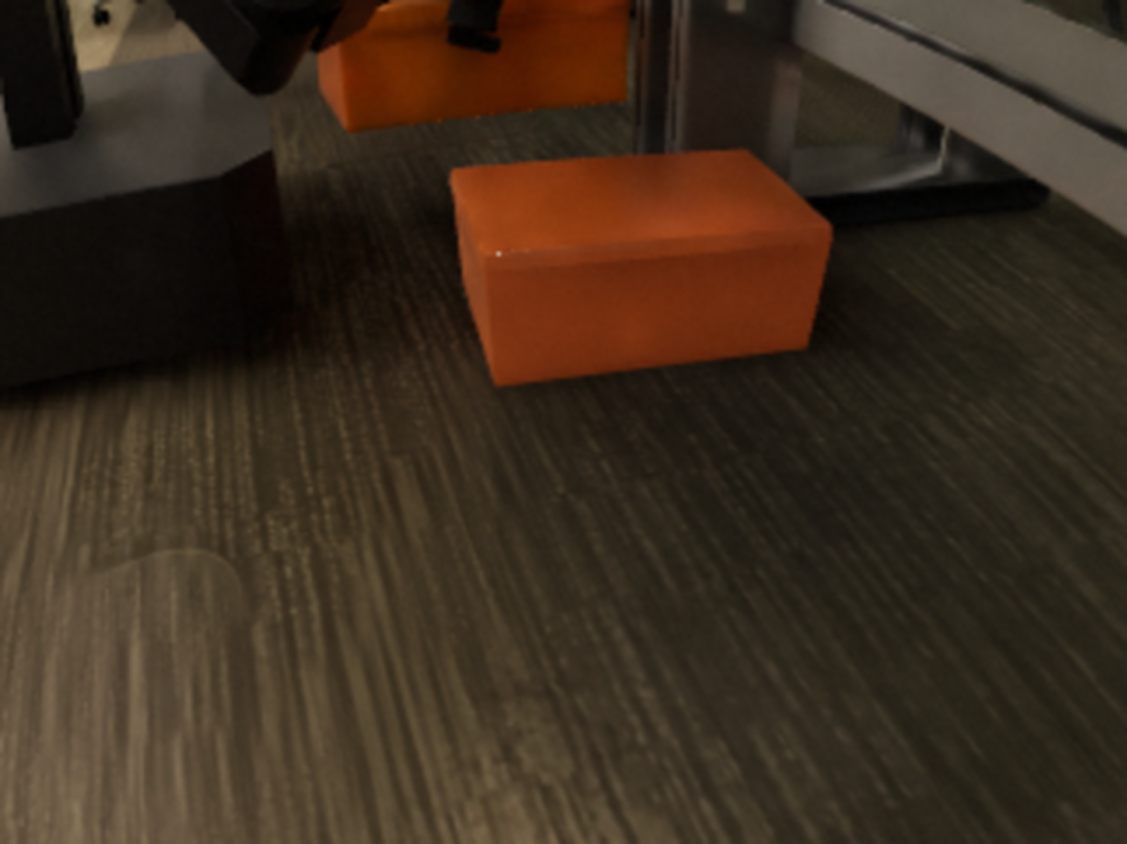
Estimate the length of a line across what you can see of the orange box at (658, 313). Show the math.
Physical span ≈ 41.9 cm
Edges: (466, 293), (811, 329)
Span in the image = √((811 - 466)² + (329 - 293)²) = 347 px
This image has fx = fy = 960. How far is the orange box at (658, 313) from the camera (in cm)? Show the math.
Distance from the camera = focal length × physical span / span in the image = 960 × 41.9 / 347 = 115.9 cm
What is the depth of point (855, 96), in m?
2.08
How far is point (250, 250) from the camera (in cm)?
103.2
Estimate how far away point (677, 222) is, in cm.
106.4
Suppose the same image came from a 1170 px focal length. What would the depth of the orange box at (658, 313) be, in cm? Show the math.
Distance from the camera = focal length × physical span / span in the image = 1170 × 41.9 / 347 = 141.3 cm
